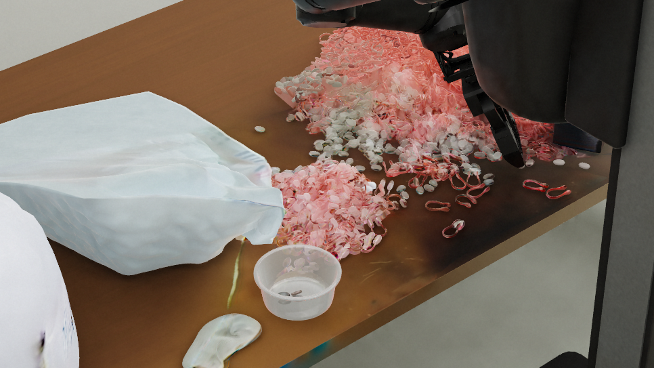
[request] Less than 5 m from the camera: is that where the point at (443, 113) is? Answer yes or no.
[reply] yes
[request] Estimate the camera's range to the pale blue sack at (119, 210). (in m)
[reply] 1.97 m
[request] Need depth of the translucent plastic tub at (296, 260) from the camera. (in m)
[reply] 2.11 m
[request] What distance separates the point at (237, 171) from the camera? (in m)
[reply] 2.30 m
